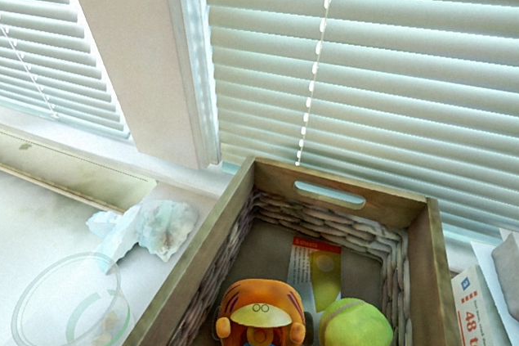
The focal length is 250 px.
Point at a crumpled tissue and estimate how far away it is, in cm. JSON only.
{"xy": [147, 225], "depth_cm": 37.7}
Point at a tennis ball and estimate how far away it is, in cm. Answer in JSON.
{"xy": [347, 343], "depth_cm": 19.4}
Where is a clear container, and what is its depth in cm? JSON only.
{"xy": [71, 316], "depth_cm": 28.2}
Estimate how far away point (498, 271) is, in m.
0.248
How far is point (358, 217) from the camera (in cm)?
27.3
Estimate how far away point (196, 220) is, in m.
0.433
